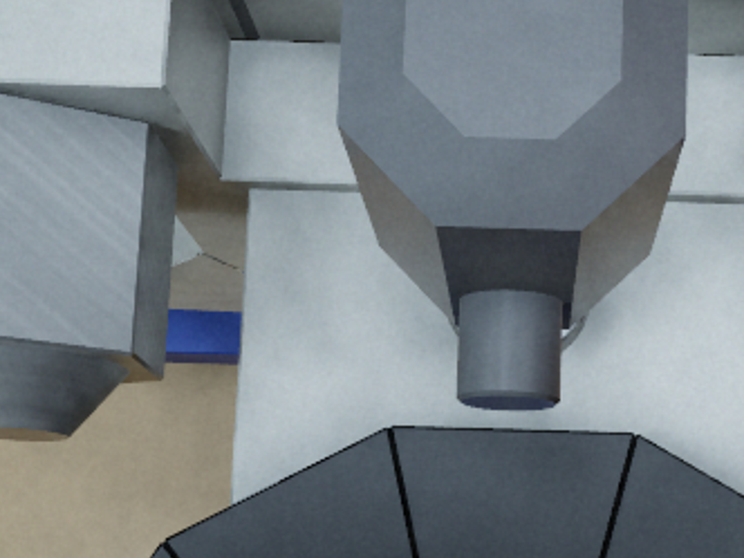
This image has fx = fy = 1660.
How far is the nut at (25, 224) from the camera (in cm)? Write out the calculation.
Actual size ≈ 2.8 cm
Opposite edges: (5, 439), (38, 98)
Apparent size = √((38 - 5)² + (439 - 98)²) = 343 px
Depth = focal length × actual size / apparent size = 1660 × 2.8 / 343 = 13.6 cm
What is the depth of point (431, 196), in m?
0.093
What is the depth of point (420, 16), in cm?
9.2
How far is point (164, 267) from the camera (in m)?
0.146
